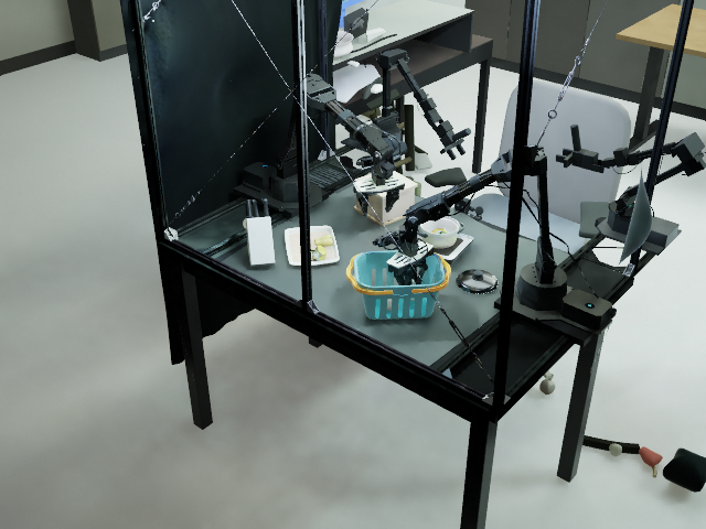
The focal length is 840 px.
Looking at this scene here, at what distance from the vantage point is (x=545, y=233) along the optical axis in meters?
2.160

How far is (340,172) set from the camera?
3011 mm

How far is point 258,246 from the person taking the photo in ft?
8.041

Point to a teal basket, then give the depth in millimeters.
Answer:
(426,304), 2223 millimeters

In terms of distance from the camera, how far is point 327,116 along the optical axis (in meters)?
2.991

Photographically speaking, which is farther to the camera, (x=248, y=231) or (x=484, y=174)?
(x=248, y=231)

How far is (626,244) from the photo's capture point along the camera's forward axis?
84.50 inches

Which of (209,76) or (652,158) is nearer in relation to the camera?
(652,158)

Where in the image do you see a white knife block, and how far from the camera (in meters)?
[265,255], 2.453 meters

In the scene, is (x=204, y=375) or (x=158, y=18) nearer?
(x=158, y=18)

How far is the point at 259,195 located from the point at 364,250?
17.95 inches

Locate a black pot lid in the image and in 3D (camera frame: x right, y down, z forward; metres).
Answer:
(489, 283), at (0.386, 0.055, 2.374)

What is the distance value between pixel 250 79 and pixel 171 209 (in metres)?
0.523

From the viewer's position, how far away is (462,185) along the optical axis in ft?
6.939

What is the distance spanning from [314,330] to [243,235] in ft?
1.642

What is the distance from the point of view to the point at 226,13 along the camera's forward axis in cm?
250.2

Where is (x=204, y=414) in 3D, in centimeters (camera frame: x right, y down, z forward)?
(-52.4, 53.2, 295.8)

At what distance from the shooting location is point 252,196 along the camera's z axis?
278.4cm

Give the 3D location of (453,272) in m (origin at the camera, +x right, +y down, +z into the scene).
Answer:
(0.296, 0.024, 2.453)

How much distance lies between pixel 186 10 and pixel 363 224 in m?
0.841
